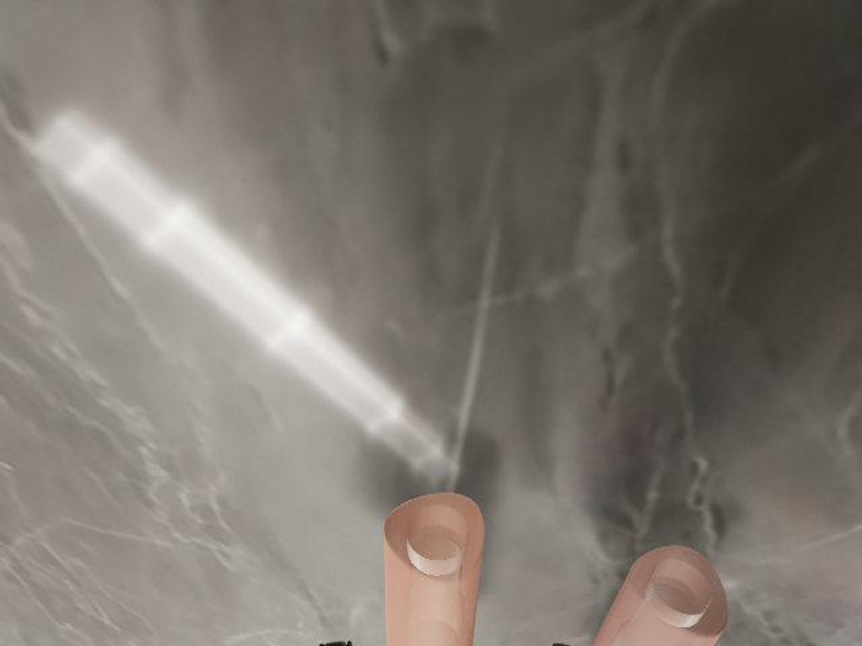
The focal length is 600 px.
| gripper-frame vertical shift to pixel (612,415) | 1.5 inches up |
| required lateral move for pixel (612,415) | Right |
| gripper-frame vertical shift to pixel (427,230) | 2.6 inches up |
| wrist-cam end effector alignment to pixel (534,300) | 0.4 inches to the right, then 2.2 inches up |
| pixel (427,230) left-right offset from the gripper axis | 0.1 inches to the left |
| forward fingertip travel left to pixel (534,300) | 0.3 inches |
